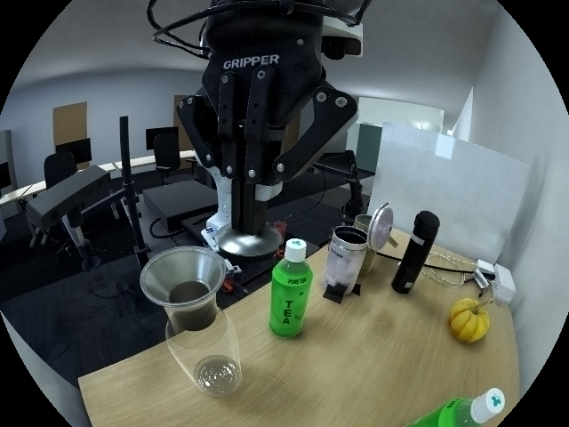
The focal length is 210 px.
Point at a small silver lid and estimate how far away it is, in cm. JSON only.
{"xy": [240, 250], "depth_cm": 13.2}
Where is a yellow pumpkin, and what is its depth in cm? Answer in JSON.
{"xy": [467, 310], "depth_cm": 31.6}
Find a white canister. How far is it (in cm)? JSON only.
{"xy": [340, 278], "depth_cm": 46.0}
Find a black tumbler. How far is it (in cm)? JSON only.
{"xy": [413, 256], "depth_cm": 44.0}
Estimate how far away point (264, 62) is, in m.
0.095
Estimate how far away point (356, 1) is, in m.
0.137
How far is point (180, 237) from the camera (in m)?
0.810
